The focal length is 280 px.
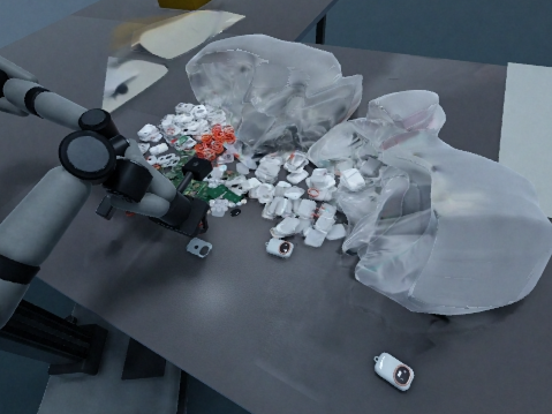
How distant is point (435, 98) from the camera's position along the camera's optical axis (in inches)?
23.75

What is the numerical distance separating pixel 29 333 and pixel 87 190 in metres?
0.634

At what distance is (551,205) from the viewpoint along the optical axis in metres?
0.632

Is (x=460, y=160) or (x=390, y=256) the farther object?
(x=460, y=160)

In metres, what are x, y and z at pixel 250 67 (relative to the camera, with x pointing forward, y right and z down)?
(0.844, -0.074, -0.399)

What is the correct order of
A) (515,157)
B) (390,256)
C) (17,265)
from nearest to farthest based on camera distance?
(17,265) < (390,256) < (515,157)

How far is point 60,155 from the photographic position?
0.344m

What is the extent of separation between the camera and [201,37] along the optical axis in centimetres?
134.5

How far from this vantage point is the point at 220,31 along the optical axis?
1.371 m

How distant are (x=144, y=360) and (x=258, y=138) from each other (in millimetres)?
853

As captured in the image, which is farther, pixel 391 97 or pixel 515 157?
pixel 515 157

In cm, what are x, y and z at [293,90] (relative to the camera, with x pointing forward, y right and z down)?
(69.1, 3.9, -27.2)

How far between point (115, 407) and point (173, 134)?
0.896 m

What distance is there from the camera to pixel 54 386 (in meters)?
0.921

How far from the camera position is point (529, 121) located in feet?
2.661

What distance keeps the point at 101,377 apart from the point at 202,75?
1.063 m

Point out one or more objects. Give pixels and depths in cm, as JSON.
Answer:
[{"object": "white bag", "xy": [475, 221], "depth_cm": 42.3}, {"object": "white sheet", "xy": [164, 44], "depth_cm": 132.8}]

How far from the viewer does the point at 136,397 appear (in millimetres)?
889
